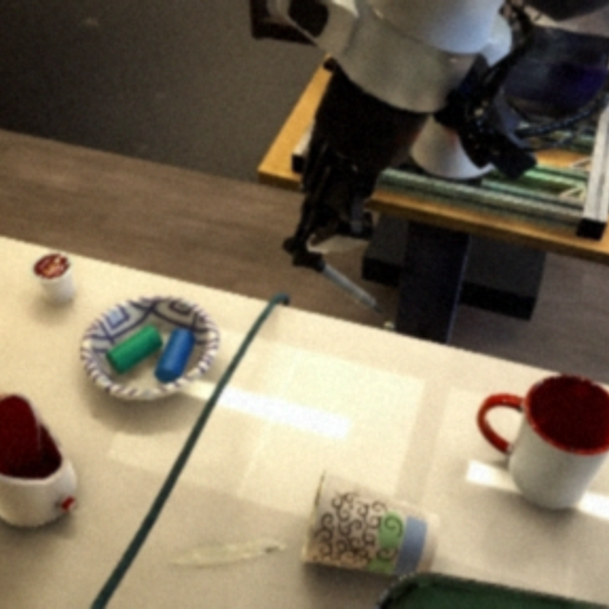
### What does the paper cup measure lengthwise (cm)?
11.6 cm

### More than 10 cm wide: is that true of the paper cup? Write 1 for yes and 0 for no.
0

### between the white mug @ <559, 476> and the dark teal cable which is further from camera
the white mug

